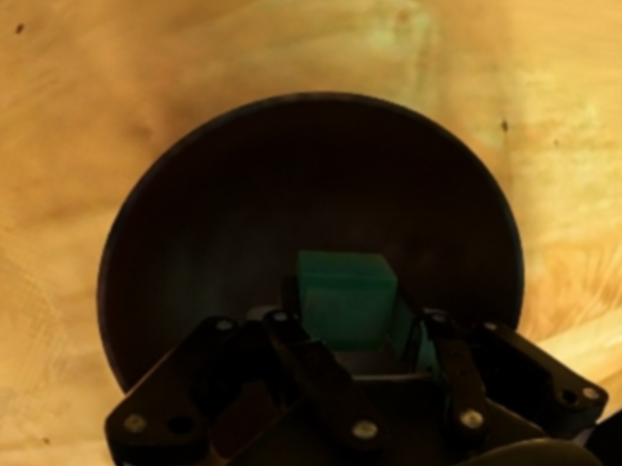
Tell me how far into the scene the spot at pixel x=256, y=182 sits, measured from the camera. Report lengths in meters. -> 0.164 m
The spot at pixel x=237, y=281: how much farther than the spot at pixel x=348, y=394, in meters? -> 0.106 m
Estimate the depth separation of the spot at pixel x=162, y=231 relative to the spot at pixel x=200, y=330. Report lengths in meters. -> 0.037 m
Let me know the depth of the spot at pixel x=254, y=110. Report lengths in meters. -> 0.105 m
